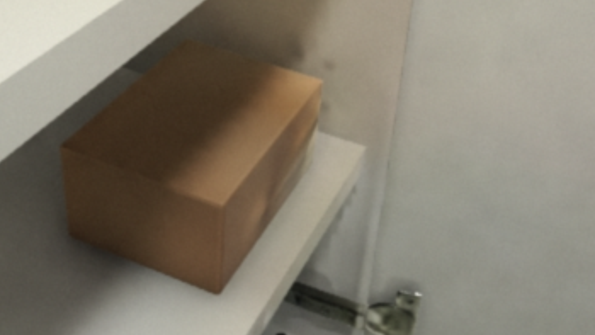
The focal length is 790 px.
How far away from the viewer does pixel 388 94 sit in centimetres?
46.3

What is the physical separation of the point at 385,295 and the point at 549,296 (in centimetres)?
11.5

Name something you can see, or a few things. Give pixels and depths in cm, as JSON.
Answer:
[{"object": "brown box", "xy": [138, 165], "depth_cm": 37.4}]

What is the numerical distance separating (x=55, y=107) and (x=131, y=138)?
0.668 feet

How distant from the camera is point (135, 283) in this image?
0.40m

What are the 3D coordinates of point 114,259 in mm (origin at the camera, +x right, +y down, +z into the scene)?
(-92, 46, 411)

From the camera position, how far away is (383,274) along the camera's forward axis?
1.843 feet

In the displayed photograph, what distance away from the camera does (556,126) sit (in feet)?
1.51

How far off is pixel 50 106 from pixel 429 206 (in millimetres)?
362

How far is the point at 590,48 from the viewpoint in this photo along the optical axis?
1.387ft

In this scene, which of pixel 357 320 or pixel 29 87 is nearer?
pixel 29 87

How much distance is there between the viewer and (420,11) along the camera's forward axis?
427 mm

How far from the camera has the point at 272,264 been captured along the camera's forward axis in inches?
16.32

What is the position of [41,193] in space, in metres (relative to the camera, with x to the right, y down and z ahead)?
(-0.139, 0.013, 0.444)

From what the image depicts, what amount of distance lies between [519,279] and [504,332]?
0.06 metres

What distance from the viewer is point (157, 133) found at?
0.39 metres
